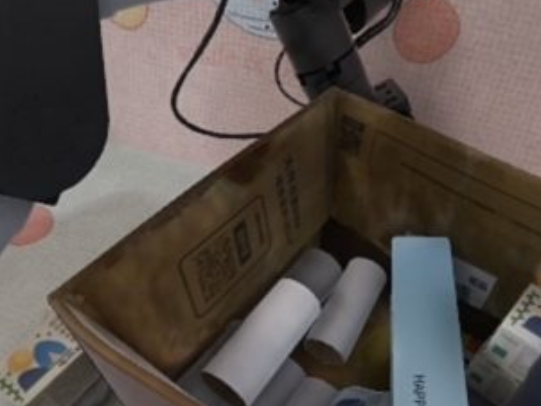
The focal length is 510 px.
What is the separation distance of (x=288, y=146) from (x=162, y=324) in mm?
150

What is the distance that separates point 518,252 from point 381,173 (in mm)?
117

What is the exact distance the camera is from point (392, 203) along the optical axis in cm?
40.0

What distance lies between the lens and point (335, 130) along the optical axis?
410 millimetres

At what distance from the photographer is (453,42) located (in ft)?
1.736

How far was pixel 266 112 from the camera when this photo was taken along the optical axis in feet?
2.077

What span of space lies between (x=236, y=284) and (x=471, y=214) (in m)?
0.180

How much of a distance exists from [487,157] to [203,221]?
19.1 centimetres

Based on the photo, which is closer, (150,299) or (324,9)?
(150,299)

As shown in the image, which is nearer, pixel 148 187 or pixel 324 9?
pixel 324 9

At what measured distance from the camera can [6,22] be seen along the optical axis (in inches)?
7.95

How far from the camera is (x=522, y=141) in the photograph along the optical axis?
52.7cm

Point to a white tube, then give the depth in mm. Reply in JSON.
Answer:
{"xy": [326, 331], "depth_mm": 408}

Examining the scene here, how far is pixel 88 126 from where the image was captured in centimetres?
24.9

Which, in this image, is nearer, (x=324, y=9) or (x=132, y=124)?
(x=324, y=9)

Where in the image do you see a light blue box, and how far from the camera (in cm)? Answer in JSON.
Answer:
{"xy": [428, 399], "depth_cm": 27.2}

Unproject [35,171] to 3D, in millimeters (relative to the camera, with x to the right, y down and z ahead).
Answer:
(-101, -12, 236)

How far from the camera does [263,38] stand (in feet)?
2.013

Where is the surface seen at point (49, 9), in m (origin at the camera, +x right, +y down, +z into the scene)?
(-0.083, -0.071, 0.213)
